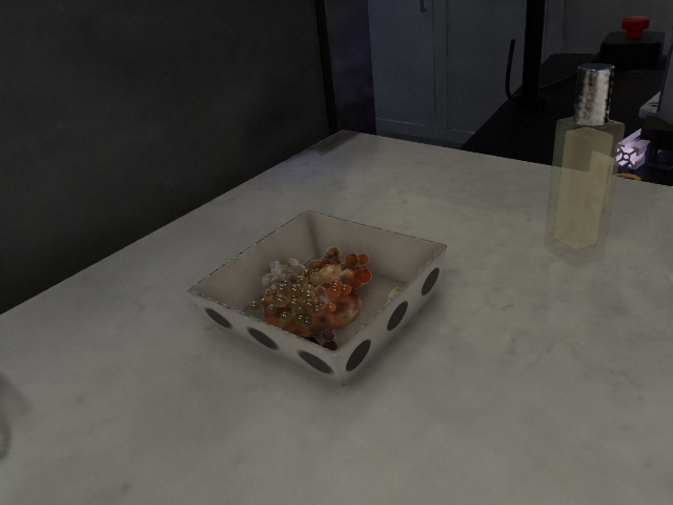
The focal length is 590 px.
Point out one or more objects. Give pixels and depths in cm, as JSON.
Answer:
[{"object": "slim clear perfume bottle", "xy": [590, 147], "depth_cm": 32.5}]

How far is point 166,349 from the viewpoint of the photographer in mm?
337

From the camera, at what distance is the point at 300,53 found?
565 mm

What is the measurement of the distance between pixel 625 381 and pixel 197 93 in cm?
38.0

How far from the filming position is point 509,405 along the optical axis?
0.901 ft

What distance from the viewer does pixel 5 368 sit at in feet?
1.108

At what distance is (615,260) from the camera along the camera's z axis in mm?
364

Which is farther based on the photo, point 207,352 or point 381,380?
point 207,352

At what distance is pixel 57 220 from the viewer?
42.6 centimetres

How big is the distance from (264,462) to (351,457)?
0.039m

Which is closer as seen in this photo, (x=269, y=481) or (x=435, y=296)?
(x=269, y=481)

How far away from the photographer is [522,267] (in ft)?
1.207

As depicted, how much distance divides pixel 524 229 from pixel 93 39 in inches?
12.85

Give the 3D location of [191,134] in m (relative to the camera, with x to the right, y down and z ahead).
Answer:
(-0.121, -0.099, 0.495)

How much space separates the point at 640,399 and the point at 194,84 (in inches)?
15.40

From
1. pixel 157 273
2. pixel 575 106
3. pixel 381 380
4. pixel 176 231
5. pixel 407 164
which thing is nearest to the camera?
pixel 381 380

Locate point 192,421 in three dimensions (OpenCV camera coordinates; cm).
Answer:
(-7.0, 8.2, 28.7)

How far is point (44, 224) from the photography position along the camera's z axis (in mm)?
420
